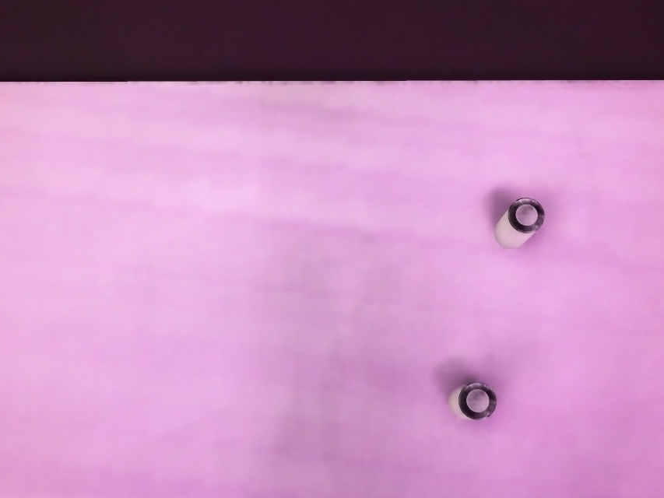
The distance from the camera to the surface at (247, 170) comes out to 21 cm.
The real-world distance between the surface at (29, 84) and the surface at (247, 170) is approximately 6 cm.
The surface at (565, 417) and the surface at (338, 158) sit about 8 cm from each other.
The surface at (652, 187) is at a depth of 20 cm.
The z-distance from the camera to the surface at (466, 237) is 20 cm.
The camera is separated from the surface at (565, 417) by 19 cm.
